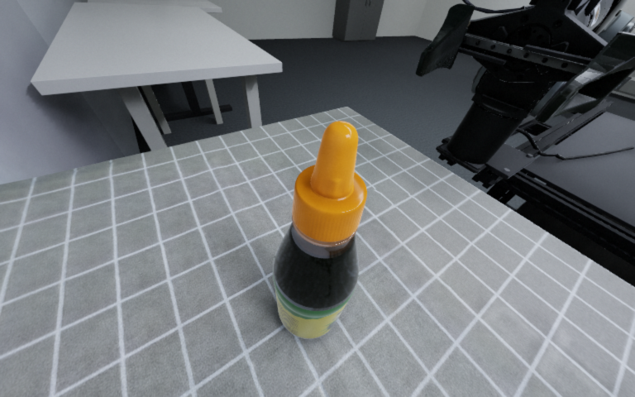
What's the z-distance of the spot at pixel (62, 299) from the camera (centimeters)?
About 18.3 cm
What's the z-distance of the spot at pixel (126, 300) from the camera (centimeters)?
About 18.7 cm
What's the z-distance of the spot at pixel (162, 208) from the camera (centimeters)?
About 25.9 cm
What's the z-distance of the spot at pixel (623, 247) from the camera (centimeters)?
About 32.8 cm
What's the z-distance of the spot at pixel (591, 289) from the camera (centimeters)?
About 23.6 cm
